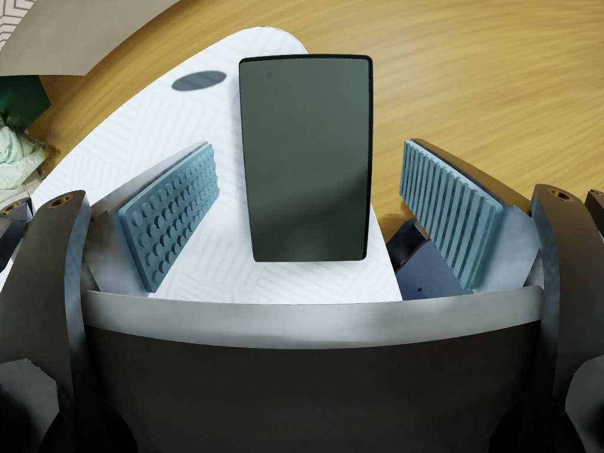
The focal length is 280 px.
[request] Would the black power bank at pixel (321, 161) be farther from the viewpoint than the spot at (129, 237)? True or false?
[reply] true
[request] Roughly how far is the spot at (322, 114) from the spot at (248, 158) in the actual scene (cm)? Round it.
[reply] That's roughly 3 centimeters.
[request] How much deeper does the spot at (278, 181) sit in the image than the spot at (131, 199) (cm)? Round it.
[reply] Looks like 5 centimeters.
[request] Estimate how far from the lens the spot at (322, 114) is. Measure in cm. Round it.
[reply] Somewhere near 10 centimeters.
